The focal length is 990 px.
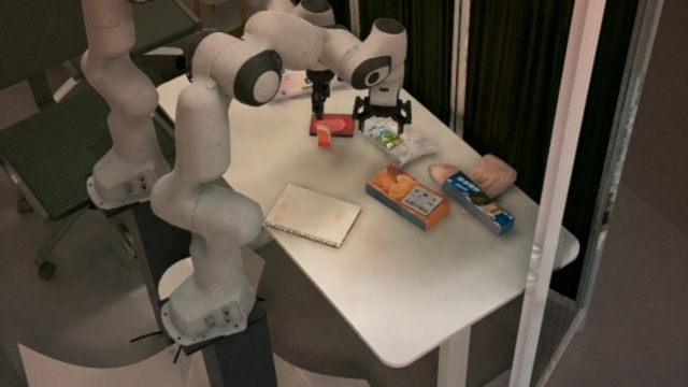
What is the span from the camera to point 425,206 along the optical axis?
2.49 m

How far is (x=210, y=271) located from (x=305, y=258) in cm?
33.2

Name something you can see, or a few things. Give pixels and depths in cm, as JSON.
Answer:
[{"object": "long blue box", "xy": [471, 196], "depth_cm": 250.9}, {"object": "white spiral notebook", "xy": [311, 214], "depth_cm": 252.8}, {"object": "orange food box", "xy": [398, 191], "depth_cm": 253.1}]

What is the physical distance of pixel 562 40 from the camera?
8.001 ft

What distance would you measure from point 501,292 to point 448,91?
0.73m

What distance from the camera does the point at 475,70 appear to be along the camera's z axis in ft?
8.83

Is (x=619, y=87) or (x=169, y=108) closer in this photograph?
(x=619, y=87)

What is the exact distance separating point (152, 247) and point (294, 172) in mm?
460

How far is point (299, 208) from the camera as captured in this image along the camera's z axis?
8.351 ft

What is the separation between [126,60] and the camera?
94.15 inches

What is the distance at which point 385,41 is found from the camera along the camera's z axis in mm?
2227

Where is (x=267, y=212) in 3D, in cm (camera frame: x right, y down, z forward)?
(-19.9, 4.9, 255.2)

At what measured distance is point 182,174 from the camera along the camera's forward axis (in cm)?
200.8

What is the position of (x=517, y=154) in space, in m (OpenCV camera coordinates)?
(0.492, -0.111, 2.795)

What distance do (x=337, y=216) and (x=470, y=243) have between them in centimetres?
34.5

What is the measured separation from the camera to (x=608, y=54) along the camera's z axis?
237.8 centimetres

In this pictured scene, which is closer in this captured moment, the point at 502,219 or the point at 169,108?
the point at 502,219

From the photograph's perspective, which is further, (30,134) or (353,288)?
(30,134)
